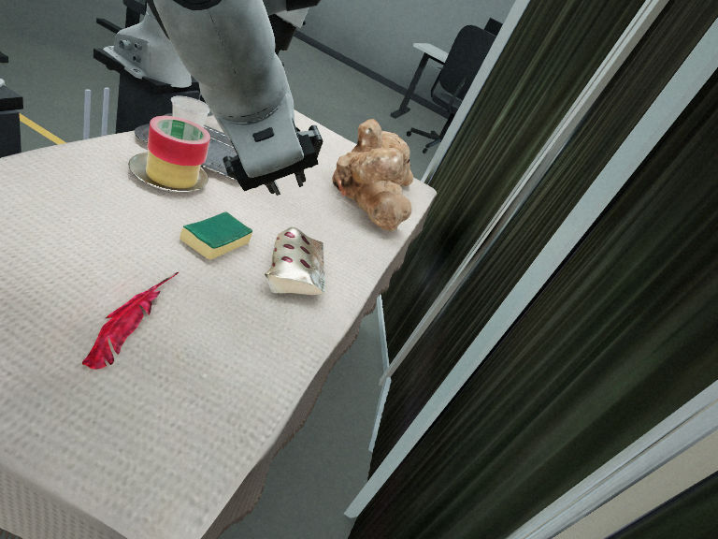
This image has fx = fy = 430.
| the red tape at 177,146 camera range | 73.8 centimetres |
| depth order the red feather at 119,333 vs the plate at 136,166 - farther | the plate |
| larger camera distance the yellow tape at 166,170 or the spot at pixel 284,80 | the yellow tape at 166,170 |
